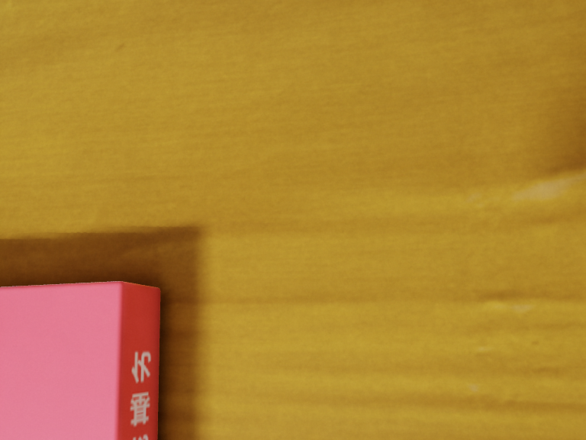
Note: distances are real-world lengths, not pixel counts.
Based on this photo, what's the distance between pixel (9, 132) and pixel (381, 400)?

16.2cm

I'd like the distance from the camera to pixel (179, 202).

21.5cm

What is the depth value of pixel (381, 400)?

18.7cm

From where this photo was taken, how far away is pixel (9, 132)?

23.9cm

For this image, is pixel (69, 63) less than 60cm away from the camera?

Yes

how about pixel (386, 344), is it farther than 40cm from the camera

No

